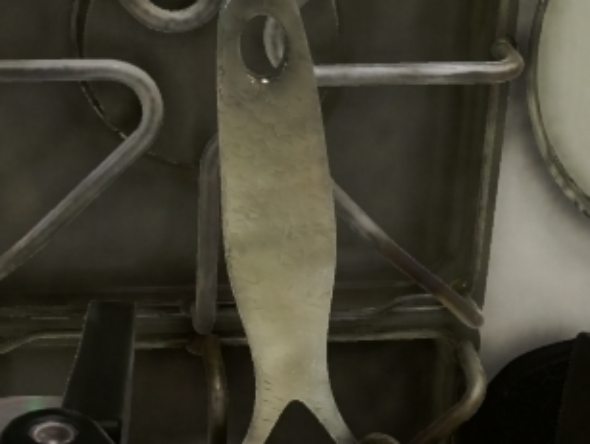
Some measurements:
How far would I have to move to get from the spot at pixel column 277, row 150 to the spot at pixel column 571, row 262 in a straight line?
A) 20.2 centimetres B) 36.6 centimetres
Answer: A) 20.2 centimetres
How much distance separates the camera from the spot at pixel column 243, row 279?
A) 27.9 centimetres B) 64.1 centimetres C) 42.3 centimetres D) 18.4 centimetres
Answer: A) 27.9 centimetres
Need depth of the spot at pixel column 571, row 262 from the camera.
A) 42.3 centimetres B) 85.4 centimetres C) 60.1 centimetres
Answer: A) 42.3 centimetres
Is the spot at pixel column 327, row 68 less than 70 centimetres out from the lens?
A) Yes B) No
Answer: A) Yes
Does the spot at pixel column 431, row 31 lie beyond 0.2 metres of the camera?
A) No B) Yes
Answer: B) Yes
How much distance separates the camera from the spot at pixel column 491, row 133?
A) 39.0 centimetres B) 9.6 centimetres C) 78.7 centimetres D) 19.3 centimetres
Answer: A) 39.0 centimetres
